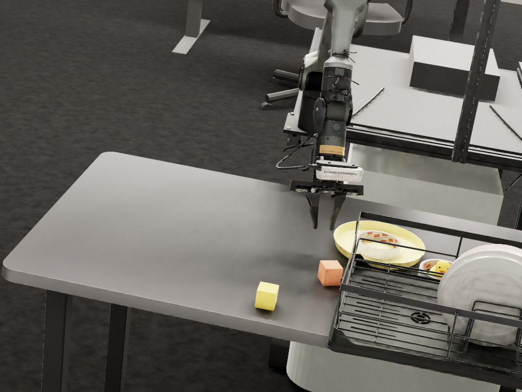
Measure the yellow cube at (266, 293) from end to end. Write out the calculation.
True size ≈ 4.7 cm
Opposite edges: (264, 309), (269, 283)
Size in the image = sqrt((269 - 264)^2 + (309 - 283)^2) = 26 px
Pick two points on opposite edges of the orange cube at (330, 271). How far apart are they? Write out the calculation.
True size ≈ 4.8 cm
Opposite edges: (330, 260), (330, 285)
Size in the image = 285 - 260 = 25 px
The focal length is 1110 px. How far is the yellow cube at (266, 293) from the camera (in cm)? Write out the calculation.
Distance from the camera = focal length * true size / size in the image = 1110 * 4.7 / 26 = 200.7 cm
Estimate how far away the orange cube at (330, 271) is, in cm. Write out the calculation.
Distance from the camera = focal length * true size / size in the image = 1110 * 4.8 / 25 = 213.1 cm
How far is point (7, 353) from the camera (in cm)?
286.9
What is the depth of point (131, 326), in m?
3.063
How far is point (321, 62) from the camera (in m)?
2.367
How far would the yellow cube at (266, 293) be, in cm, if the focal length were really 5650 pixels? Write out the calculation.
Distance from the camera = focal length * true size / size in the image = 5650 * 4.7 / 26 = 1021.3 cm
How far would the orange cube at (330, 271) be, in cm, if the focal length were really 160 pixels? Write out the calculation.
Distance from the camera = focal length * true size / size in the image = 160 * 4.8 / 25 = 30.7 cm
